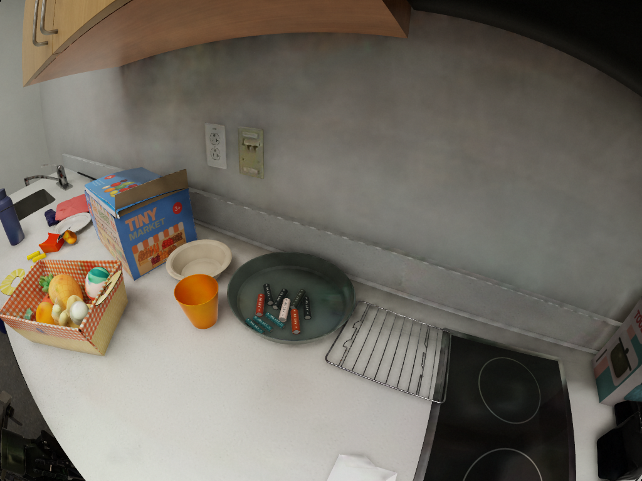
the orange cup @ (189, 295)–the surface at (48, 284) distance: 339mm.
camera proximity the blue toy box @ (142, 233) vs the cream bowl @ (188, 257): The blue toy box.
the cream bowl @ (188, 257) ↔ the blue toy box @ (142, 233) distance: 126mm.
